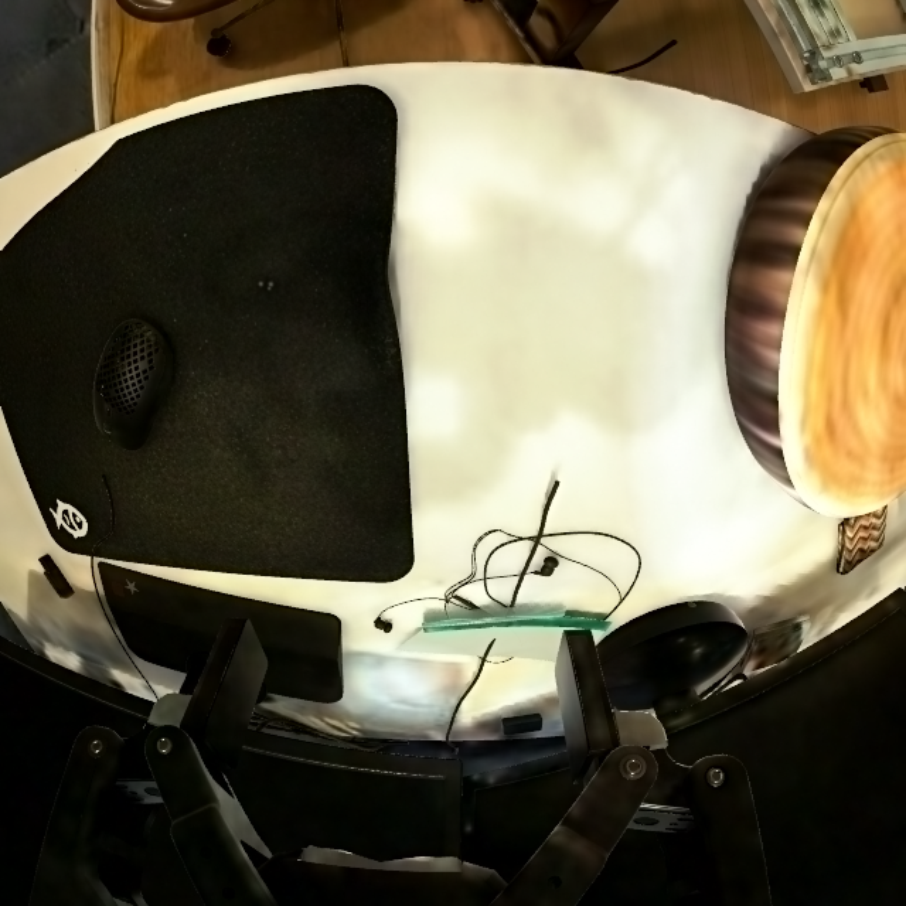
TCP correction for point x=742, y=735 ... Right by 0.292 metres / down by 0.291 metres
the black mouse mat at x=256, y=384 horizontal side vs hand ... Left
point x=633, y=254 left-right relation to gripper ... Right
